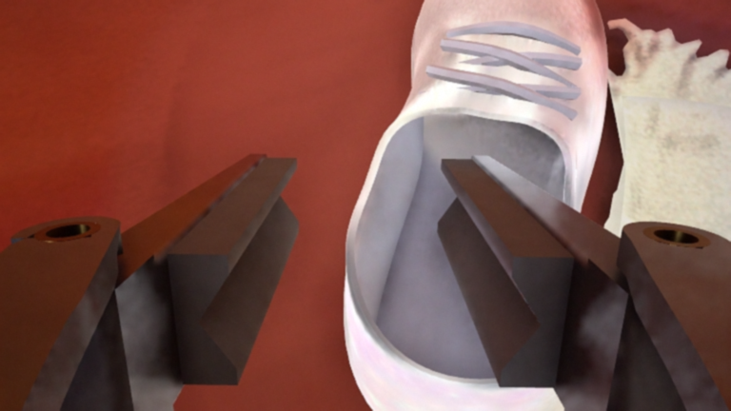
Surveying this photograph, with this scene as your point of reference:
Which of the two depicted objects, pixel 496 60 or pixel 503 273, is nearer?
pixel 503 273

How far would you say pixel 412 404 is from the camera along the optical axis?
3.51 inches

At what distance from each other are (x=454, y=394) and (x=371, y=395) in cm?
2.1

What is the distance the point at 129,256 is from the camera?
5.5 cm

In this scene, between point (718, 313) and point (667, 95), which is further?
point (667, 95)

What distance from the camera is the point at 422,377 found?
8.2 centimetres

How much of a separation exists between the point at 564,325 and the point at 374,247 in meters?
0.071

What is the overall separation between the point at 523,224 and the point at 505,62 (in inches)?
2.78

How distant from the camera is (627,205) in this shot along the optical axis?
0.146m

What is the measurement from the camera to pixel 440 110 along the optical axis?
0.112 metres

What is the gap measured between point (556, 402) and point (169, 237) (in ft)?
0.247

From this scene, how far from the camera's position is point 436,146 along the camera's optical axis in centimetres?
15.6

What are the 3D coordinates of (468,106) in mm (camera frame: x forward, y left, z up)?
(111, -24, 23)

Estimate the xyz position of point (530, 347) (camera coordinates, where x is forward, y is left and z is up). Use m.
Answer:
(0.063, -0.022, -0.019)

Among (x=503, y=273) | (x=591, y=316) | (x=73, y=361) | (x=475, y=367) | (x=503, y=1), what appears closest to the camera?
(x=73, y=361)

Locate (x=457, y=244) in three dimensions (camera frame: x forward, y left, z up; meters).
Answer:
(0.103, -0.020, -0.008)

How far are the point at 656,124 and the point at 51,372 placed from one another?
0.173m

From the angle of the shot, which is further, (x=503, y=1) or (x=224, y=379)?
(x=503, y=1)

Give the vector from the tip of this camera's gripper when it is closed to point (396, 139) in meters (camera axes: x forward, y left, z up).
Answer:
(0.011, -0.008, 0.016)

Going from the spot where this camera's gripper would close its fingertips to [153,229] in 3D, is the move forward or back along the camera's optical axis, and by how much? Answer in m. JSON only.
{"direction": "back", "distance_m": 0.056}

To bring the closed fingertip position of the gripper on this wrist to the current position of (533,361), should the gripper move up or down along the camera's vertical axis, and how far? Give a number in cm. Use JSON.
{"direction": "down", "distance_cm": 2.3}

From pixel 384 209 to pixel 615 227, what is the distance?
7.5cm

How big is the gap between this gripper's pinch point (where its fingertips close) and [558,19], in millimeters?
82

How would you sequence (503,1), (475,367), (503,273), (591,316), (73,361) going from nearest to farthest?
(73,361) → (591,316) → (503,273) → (475,367) → (503,1)

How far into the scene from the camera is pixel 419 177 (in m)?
0.151

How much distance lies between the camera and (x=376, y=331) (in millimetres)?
86

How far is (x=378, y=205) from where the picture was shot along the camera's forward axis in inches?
5.08
